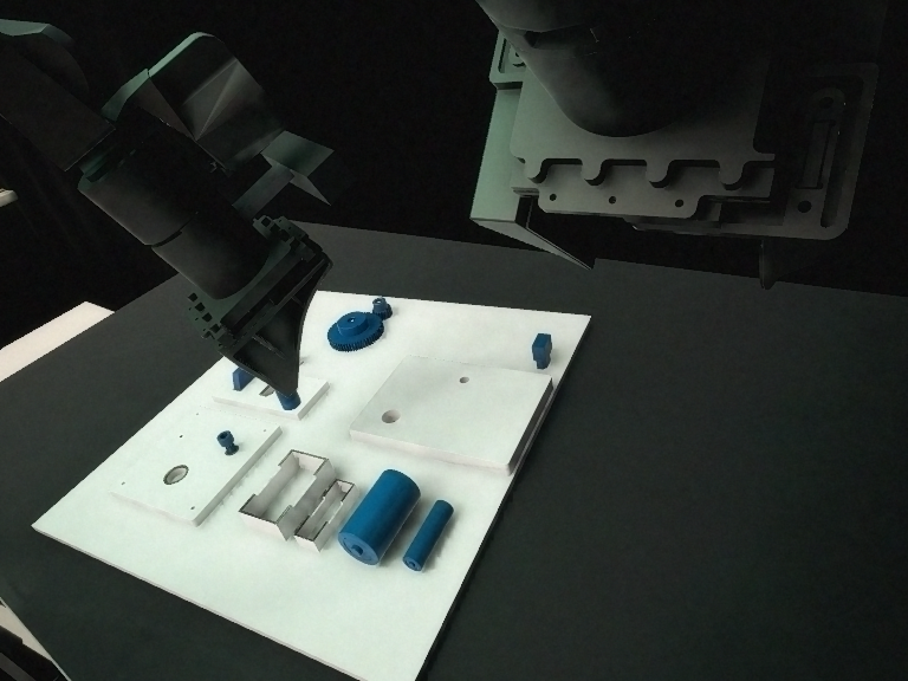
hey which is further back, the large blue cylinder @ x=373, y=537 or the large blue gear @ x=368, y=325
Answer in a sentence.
The large blue gear lies farther out.
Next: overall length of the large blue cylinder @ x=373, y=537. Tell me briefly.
Around 65 millimeters long.
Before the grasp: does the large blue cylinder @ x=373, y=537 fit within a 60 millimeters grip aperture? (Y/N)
Y
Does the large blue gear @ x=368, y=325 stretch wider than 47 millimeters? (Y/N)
Y
